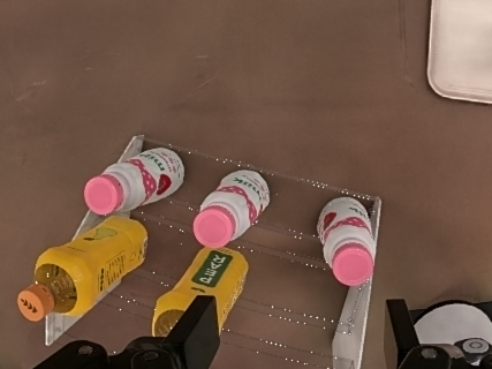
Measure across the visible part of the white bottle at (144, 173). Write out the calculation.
Physical size ≈ 6.0 cm
Edge pixels: (138, 155), (154, 201)
Apparent size = √((154 − 138)² + (201 − 155)²) = 49 px
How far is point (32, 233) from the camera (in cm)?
63.4
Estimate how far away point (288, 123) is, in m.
0.60
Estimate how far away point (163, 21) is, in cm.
59.0
